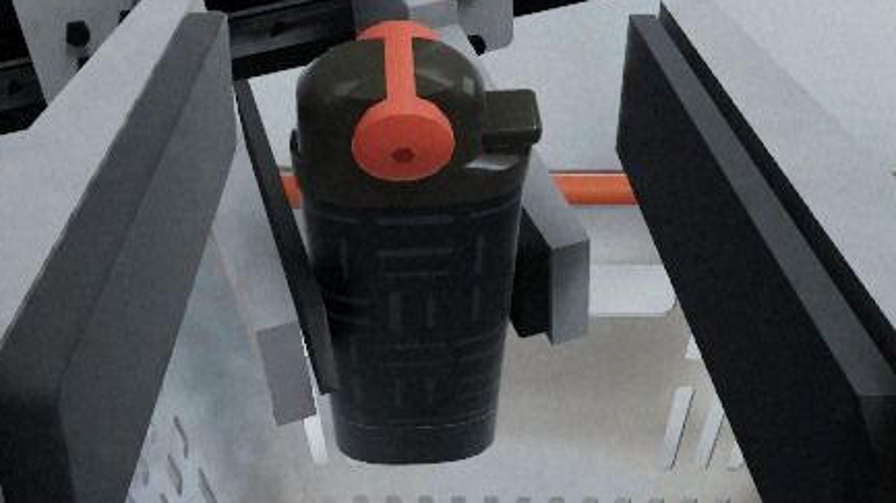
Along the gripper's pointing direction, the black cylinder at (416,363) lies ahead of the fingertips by 9 millimetres.
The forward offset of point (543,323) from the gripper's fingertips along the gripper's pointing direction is 9 millimetres.
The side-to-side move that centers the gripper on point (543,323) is 13 millimetres right.
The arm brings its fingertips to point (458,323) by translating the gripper 4 millimetres right, 30 millimetres down and 7 millimetres forward.
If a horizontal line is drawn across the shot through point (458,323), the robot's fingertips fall above it.
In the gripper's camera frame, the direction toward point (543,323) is down.
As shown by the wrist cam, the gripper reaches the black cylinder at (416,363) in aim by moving down.
